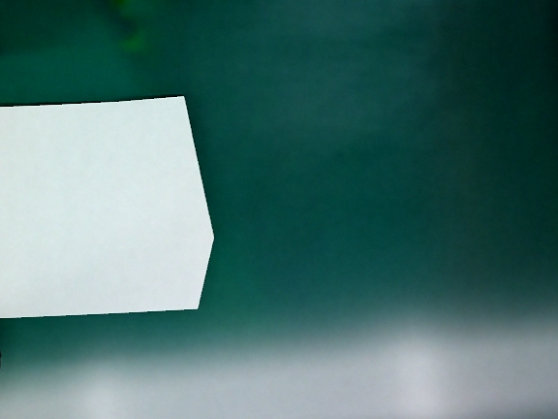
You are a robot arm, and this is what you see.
**Question:** What distance is point <174, 269> from the camera at? Give it in millimetres.
**Answer:** 188 millimeters

**Question:** Length of the straight line joining point <126, 306> and point <92, 151>? Give it in millimetres.
**Answer:** 45 millimeters

**Question:** Could you tell me how far apart point <174, 269> and point <41, 259> really are? Give it in millimetres.
**Answer:** 38 millimeters

**Question:** Give the depth of point <92, 151> relative to the camera. Give it in millimetres.
**Answer:** 187 millimeters

**Question:** Estimate how far from the lens point <111, 136> is. Give it in millimetres.
**Answer:** 187 millimeters

**Question:** Compute the depth of point <41, 259> in camera coordinates. Give it in millimetres.
**Answer:** 187 millimeters

**Question:** What is the true 3D distance from point <111, 136> to point <150, 246>? Give it in millimetres.
**Answer:** 33 millimeters

**Question:** Find the depth of point <150, 246>. Give it in millimetres.
**Answer:** 188 millimeters

